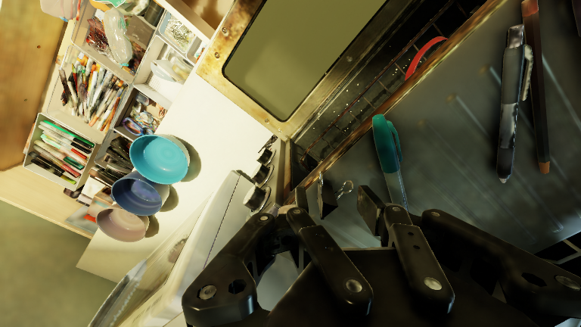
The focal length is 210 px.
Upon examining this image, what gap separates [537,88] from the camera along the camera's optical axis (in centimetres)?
16.4

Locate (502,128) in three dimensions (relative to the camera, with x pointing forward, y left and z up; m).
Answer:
(0.179, -0.183, 0.030)

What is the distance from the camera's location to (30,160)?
66.2 cm

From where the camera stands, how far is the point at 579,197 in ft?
0.737

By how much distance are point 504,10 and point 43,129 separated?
983 mm

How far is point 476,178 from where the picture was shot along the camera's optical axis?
0.695 ft

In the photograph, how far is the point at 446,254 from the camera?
0.114m

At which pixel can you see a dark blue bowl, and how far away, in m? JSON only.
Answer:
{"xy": [130, 194], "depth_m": 0.511}

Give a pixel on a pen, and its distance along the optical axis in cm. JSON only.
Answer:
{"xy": [517, 54], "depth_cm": 14.8}

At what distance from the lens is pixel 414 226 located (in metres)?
0.096

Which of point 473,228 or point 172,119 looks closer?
point 473,228

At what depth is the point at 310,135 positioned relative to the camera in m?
0.381

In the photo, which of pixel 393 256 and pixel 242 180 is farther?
pixel 242 180

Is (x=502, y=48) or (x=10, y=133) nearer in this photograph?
(x=502, y=48)

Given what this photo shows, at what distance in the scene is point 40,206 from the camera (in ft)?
2.160

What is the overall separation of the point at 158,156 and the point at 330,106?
1.299 ft

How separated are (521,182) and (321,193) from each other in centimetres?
21.0

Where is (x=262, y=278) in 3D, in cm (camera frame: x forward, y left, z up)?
(33.1, 4.4, -18.2)

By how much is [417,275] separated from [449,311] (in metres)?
0.011

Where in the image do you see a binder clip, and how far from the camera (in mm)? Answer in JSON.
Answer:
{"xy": [325, 191], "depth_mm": 203}
